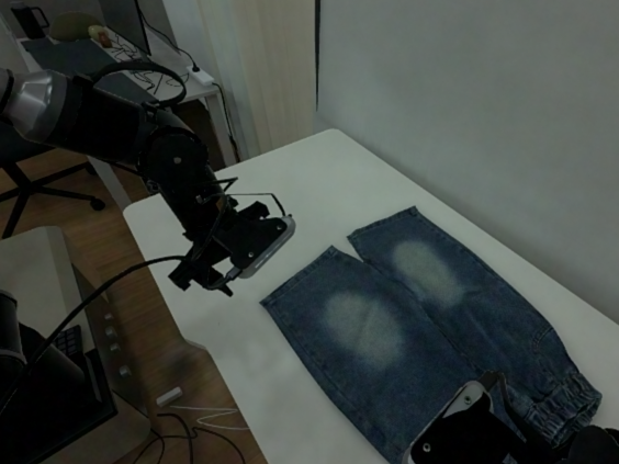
Tell me how far into the scene the spot at pixel (393,223) sits, measured from the camera. Tell me briefly.
Answer:
Approximately 30.1 in.
From where this photo was taken, how far away is the spot at pixel (222,22)? Tell me briefly.
Answer:
I'd estimate 60.5 in.
closer to camera: the spot at pixel (526,91) or the spot at pixel (552,462)? Tell me briefly.
Answer:
The spot at pixel (552,462) is closest.
The spot at pixel (419,67) closer than 10 in to the lens?
Answer:
No
What's the depth to the spot at pixel (581,335)? Tell me briefly.
Answer:
21.2 in or so.
the depth at the spot at pixel (274,279)? Tell me briefly.
Answer:
Roughly 28.1 in from the viewpoint.
How far is the spot at pixel (552,462) located from the spot at pixel (274,279)? Tell me briefly.
Answer:
~22.2 in
